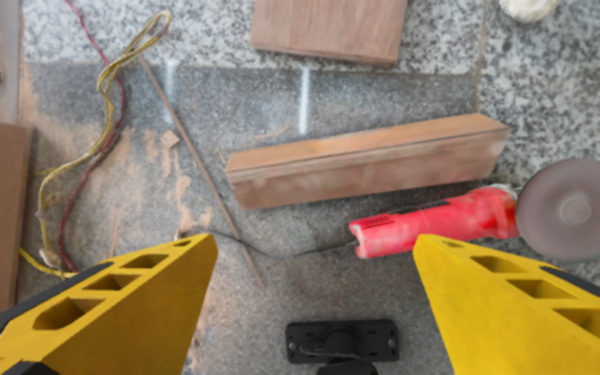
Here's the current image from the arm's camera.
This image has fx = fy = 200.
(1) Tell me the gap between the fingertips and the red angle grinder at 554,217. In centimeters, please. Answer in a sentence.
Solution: The red angle grinder at 554,217 is located 35 cm from the end effector's fingertips.
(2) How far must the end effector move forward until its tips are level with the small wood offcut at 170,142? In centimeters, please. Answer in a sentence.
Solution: The forward distance from the fingertips along the approach axis to the small wood offcut at 170,142 is 30 cm.
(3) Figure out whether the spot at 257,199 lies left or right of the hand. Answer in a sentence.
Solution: Relative to my fingers, the spot at 257,199 is on my left.
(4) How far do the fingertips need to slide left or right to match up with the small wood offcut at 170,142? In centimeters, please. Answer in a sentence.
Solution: The off-center distance of the small wood offcut at 170,142 from the gripper centerline is 26 cm left.
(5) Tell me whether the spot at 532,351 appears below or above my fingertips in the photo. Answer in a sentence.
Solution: In the photo, the spot at 532,351 is below the fingertips.
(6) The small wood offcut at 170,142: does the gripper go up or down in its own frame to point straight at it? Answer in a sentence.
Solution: To aim directly at the small wood offcut at 170,142, the end effector must shift, in its own frame, down.
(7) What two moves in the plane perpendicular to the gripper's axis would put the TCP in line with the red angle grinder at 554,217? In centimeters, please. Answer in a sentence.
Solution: To center the red angle grinder at 554,217 on the tool axis, the gripper moves 30 cm right and 9 cm down.
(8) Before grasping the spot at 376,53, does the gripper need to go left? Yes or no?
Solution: No
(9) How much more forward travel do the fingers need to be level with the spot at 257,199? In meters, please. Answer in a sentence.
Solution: Looking down the gripper's axis, the fingertips are behind the spot at 257,199 by 0.22 m.
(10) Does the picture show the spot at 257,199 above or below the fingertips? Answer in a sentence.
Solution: The spot at 257,199 appears above the fingertips in the picture.
